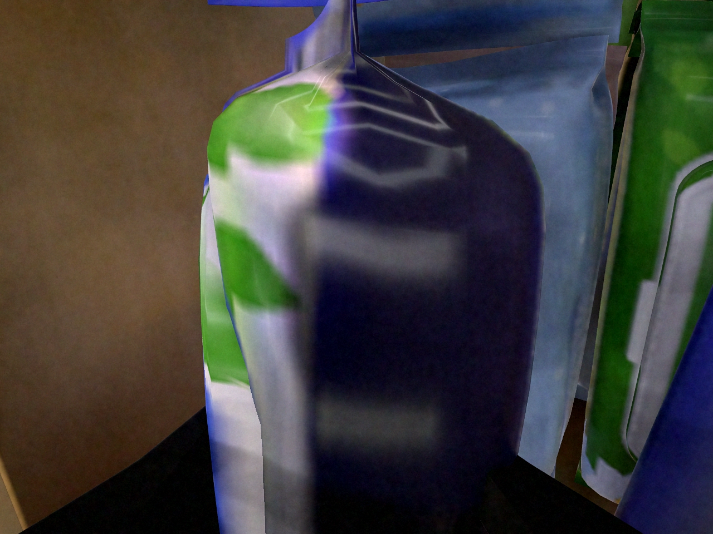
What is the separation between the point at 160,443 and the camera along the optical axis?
81mm

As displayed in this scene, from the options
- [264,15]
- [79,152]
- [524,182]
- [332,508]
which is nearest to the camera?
[524,182]

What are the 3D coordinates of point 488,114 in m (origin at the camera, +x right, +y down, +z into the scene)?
(0.042, -0.048, 0.152)

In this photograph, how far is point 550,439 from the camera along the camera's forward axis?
0.573 ft

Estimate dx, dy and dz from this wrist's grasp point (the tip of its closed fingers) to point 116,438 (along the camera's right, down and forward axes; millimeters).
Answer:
(-64, 15, 27)

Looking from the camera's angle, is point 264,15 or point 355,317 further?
point 264,15

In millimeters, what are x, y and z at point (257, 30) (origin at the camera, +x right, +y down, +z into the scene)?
(-35, -83, 170)

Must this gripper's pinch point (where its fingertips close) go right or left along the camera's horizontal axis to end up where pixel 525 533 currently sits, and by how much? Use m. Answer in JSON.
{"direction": "right", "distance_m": 0.026}

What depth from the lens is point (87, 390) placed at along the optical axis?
0.419 feet

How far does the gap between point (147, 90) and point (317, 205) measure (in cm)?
9.3

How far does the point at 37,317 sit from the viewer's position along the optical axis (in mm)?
111

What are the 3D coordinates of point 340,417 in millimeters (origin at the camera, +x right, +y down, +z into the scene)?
(-2, 23, 73)

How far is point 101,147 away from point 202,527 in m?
0.09

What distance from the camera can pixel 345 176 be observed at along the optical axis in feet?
0.20

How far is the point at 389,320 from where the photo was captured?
6.6 centimetres

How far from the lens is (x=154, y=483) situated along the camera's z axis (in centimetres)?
6.8

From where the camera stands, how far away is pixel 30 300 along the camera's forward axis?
10.9 centimetres

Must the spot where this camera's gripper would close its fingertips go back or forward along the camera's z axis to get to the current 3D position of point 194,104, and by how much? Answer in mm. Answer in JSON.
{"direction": "forward", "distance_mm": 35}

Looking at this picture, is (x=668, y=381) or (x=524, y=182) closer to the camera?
(x=524, y=182)

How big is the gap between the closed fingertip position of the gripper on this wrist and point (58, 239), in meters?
0.08

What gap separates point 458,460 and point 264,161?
5.1 centimetres

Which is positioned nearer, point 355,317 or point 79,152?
point 355,317

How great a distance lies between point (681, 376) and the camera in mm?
123

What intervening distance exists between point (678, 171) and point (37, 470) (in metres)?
0.19

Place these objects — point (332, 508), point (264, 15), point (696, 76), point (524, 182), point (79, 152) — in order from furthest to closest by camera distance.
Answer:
point (264, 15) → point (696, 76) → point (79, 152) → point (332, 508) → point (524, 182)

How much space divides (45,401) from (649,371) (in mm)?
175

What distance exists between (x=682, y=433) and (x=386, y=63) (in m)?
0.20
